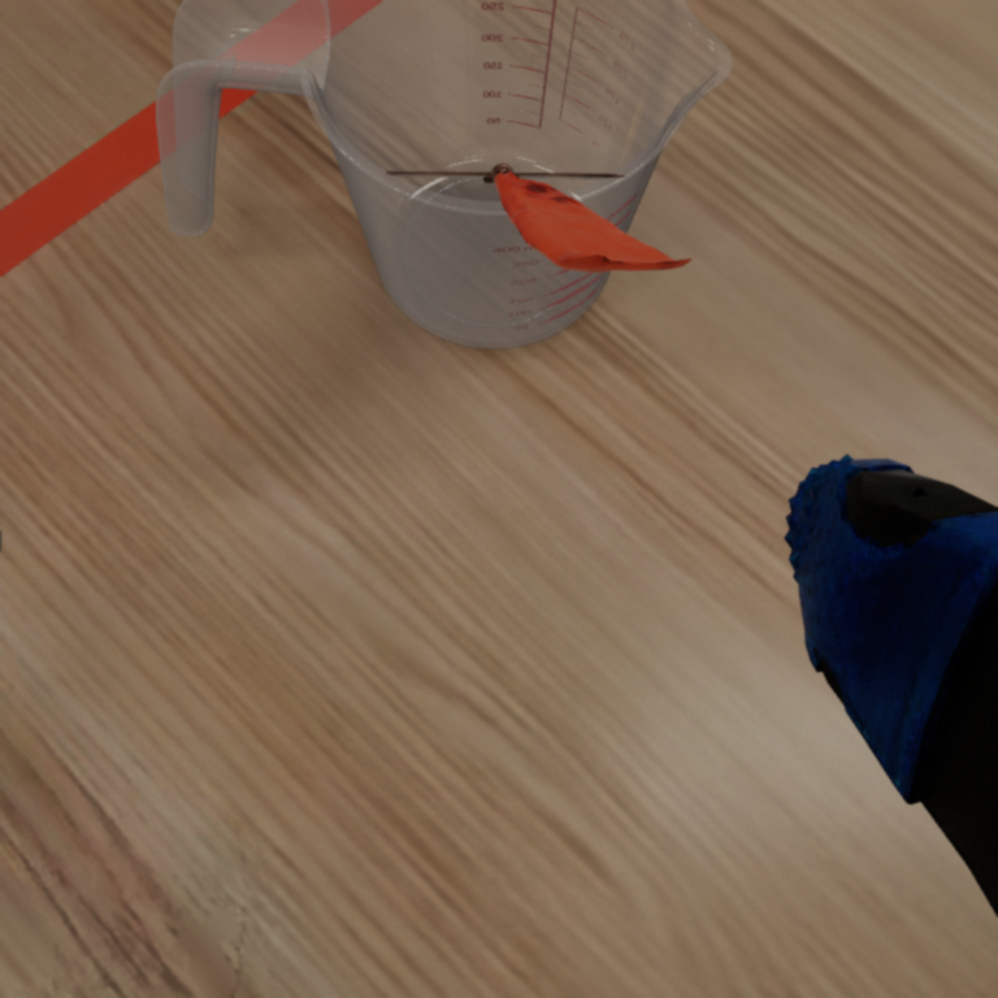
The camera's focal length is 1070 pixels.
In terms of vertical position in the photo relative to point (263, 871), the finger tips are further up.
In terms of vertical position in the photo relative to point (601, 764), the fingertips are further up.
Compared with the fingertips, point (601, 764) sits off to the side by 0.037 meters to the right.
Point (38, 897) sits 0.205 meters from the gripper's fingertips.
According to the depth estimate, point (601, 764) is 0.280 meters from the camera.
